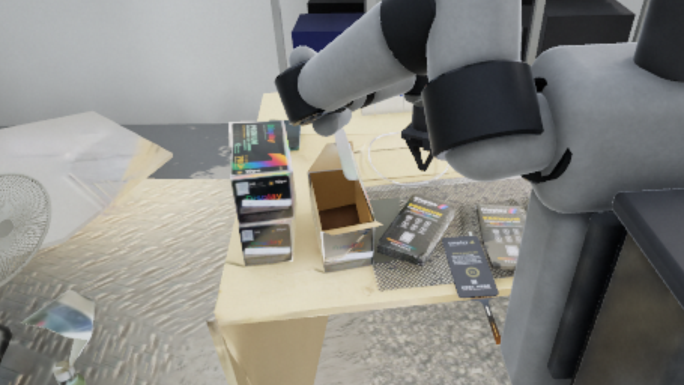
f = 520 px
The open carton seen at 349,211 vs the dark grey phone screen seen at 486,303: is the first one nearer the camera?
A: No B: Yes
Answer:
A
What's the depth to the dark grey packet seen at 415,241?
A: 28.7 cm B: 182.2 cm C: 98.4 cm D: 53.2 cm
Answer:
C
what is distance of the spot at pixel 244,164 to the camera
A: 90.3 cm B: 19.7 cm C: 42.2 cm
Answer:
A
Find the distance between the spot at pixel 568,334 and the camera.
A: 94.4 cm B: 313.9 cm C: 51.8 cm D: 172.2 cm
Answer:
C
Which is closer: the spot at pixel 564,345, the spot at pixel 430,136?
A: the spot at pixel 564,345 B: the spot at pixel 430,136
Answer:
B
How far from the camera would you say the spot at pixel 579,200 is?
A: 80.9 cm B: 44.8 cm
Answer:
B
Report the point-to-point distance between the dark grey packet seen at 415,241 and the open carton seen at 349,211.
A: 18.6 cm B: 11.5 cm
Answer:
A
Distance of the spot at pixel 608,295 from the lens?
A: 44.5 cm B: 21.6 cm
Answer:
A
